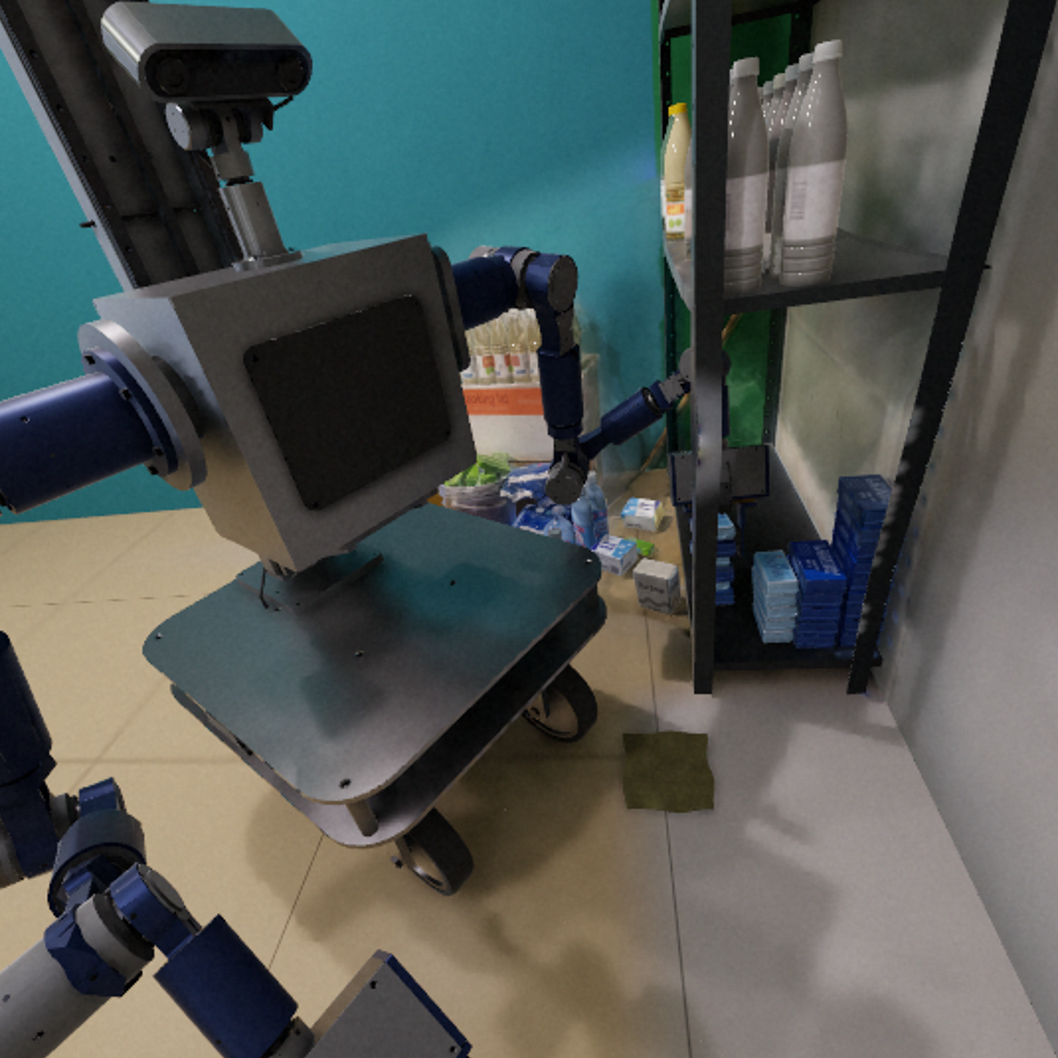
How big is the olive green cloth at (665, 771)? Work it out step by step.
Actual size ≈ 14.4 cm
Edge pixels: (622, 771), (711, 771)
Size in pixels = 711 − 622 = 89 px
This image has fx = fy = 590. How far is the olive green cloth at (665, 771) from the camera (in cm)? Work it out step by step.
Depth = focal length × actual size ÷ size in pixels = 590 × 14.4 ÷ 89 = 95.5 cm
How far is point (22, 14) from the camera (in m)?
0.528
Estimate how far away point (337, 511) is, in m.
0.625
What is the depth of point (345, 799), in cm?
59.5
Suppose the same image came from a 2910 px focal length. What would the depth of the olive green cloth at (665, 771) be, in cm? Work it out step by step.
Depth = focal length × actual size ÷ size in pixels = 2910 × 14.4 ÷ 89 = 470.8 cm
